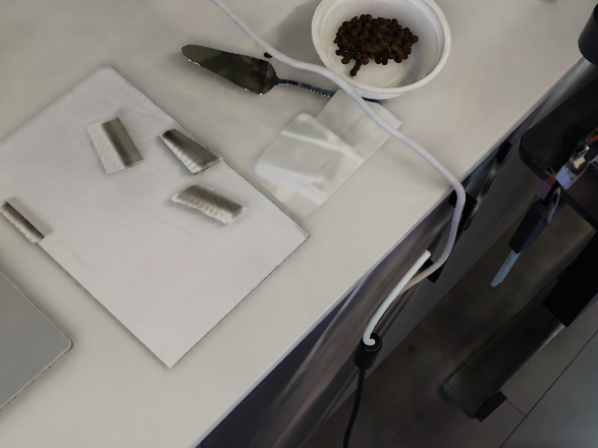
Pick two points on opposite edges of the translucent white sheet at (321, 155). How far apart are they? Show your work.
True size ≈ 8.9 cm
Edge pixels: (289, 123), (345, 180)
Size in pixels = √((345 - 289)² + (180 - 123)²) = 80 px
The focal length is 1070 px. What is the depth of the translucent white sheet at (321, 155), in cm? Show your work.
Depth = focal length × true size / size in pixels = 1070 × 8.9 / 80 = 119.0 cm
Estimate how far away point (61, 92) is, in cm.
117.9
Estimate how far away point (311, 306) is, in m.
1.07
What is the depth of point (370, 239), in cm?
111.0
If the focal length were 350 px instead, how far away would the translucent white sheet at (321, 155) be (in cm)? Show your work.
Depth = focal length × true size / size in pixels = 350 × 8.9 / 80 = 38.9 cm
